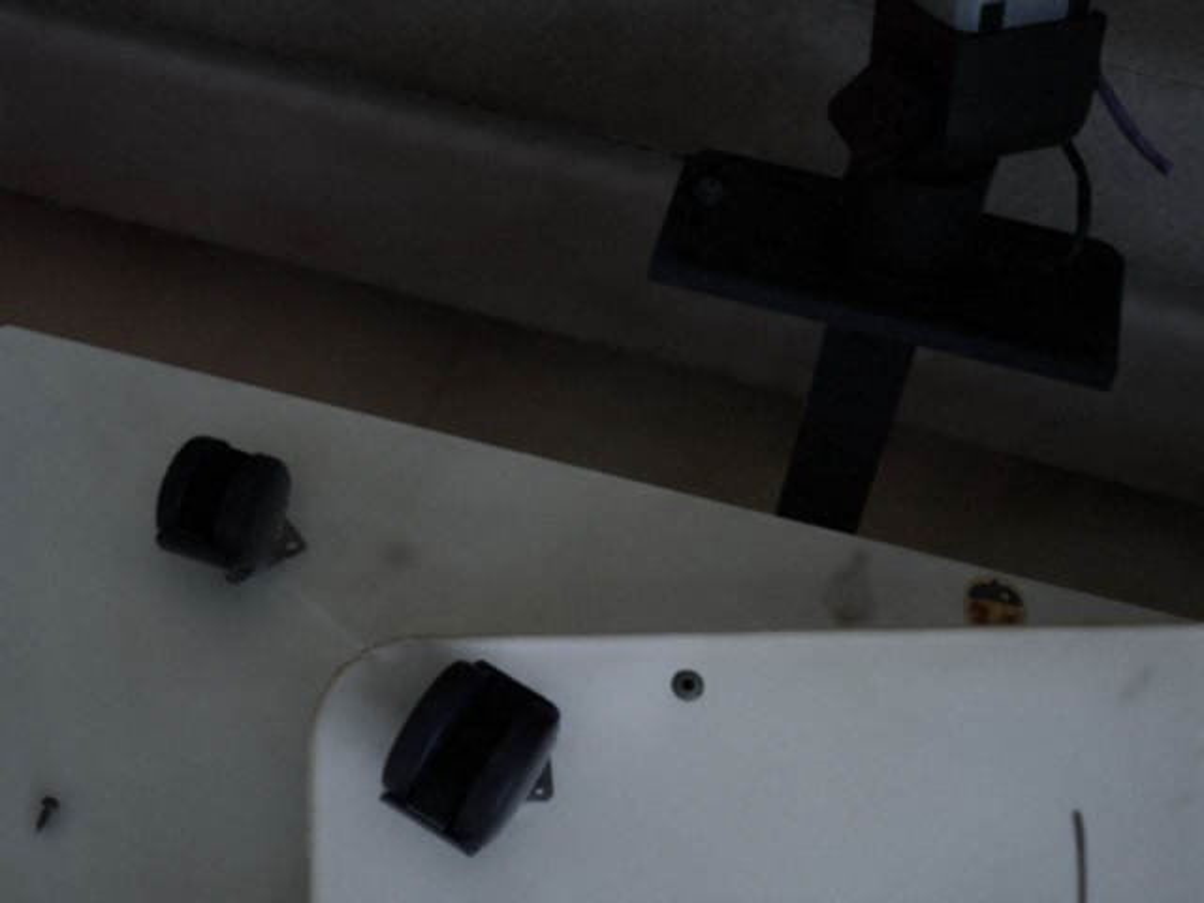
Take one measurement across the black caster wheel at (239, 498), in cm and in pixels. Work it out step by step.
Real span ≈ 4.4 cm
Edge pixels: (216, 569), (254, 453)
Span in pixels = √((254 - 216)² + (569 - 453)²) = 122 px
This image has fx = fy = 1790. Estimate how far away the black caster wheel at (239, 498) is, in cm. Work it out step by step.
Depth = focal length × real span / span in pixels = 1790 × 4.4 / 122 = 64.6 cm
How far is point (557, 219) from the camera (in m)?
1.107
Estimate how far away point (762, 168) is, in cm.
83.2
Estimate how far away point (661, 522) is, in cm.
71.7
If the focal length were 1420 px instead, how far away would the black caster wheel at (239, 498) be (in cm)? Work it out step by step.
Depth = focal length × real span / span in pixels = 1420 × 4.4 / 122 = 51.2 cm
